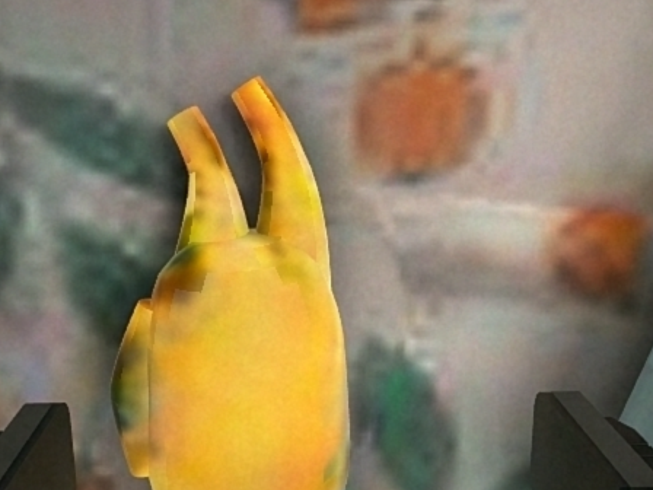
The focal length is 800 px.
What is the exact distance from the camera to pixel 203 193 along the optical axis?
0.156 meters

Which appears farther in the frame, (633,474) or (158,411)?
(158,411)

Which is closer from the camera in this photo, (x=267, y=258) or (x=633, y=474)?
(x=633, y=474)

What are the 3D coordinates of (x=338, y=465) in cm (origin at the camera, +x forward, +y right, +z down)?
(15.6, 0.2, 4.4)

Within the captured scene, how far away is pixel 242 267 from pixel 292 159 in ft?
0.087

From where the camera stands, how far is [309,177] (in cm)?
16.0

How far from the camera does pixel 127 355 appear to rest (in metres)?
0.151

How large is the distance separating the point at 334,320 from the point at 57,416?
54mm

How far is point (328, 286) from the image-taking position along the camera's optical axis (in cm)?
15.7

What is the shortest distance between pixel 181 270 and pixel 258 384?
0.084 ft

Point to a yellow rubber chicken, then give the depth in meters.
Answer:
(203, 390), 0.141 meters

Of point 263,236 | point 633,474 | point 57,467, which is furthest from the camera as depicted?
point 263,236

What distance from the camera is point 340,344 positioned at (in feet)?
0.509

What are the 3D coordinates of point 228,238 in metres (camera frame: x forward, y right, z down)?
(0.155, -0.019, -0.001)

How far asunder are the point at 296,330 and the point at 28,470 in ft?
0.167

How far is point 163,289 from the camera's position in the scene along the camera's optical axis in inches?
5.82

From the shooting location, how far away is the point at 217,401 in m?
0.141

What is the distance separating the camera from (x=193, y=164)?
0.158 m
